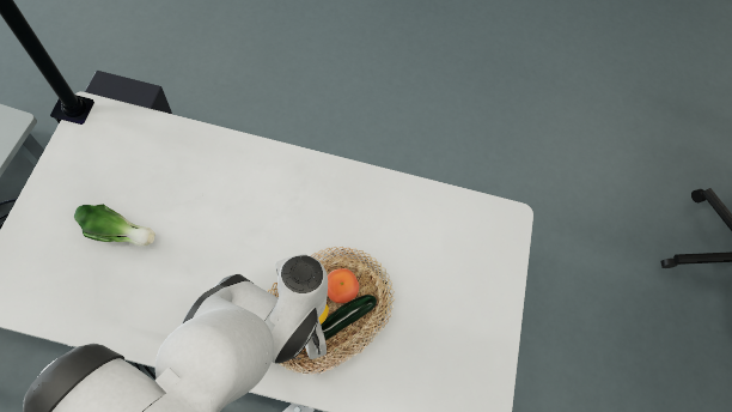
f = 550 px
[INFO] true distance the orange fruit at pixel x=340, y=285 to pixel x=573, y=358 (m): 1.21
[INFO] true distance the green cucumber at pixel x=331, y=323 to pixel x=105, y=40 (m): 1.88
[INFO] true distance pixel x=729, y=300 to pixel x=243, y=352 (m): 2.21
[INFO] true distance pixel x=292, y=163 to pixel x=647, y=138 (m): 1.79
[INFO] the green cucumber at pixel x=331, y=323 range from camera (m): 1.18
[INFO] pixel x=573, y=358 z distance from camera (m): 2.01
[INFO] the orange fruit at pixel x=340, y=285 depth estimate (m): 1.20
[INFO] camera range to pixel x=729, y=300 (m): 2.16
